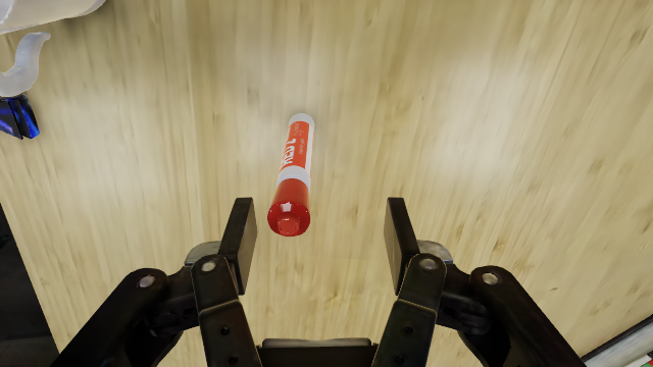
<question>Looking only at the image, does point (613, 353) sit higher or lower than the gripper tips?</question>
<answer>lower</answer>
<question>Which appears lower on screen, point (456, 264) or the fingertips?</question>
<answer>point (456, 264)</answer>
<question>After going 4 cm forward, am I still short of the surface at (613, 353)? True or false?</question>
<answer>true</answer>
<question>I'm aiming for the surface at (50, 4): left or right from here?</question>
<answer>left</answer>
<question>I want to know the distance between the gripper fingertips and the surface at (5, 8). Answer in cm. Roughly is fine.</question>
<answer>approximately 20 cm</answer>
